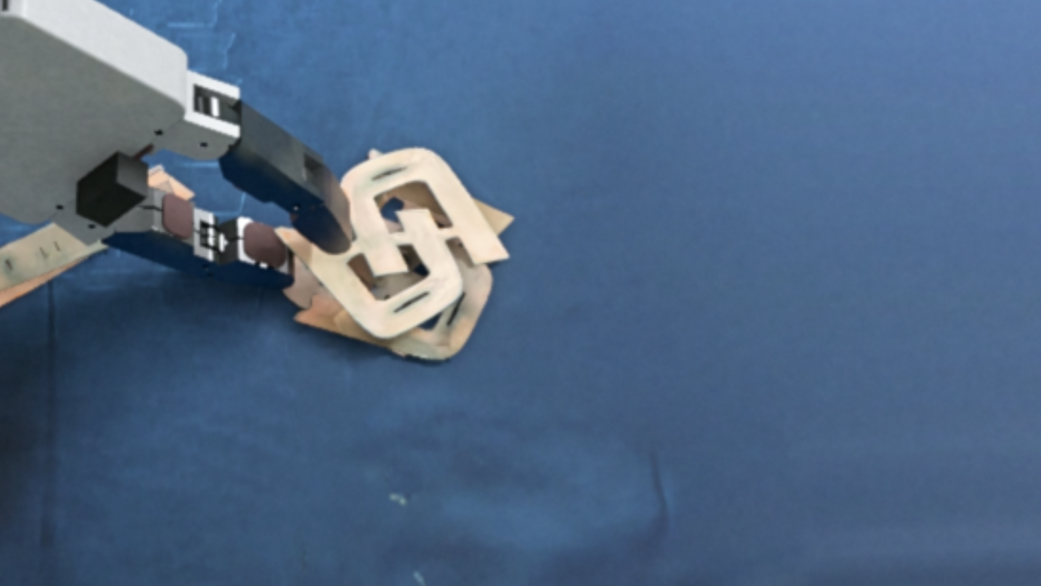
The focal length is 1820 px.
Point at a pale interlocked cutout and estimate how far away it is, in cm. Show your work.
Pixel: (482, 240)
Edges: (344, 177), (446, 307)
Apparent span = sqrt((446 - 344)^2 + (307 - 177)^2) = 165 px
Physical span: about 11.3 cm
Distance from the camera = focal length * physical span / apparent span = 1820 * 11.3 / 165 = 124.6 cm
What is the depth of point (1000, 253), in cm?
123.3
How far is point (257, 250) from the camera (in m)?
1.166
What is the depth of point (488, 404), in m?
1.162
